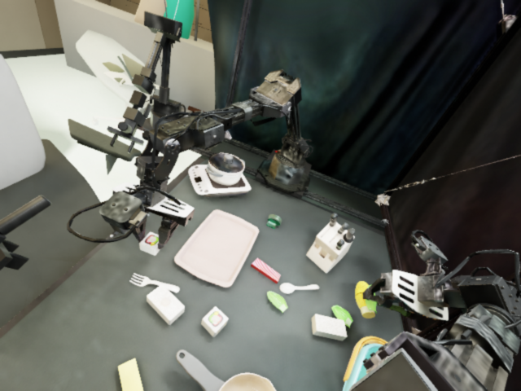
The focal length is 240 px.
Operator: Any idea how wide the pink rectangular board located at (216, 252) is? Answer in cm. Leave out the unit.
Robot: 15.3
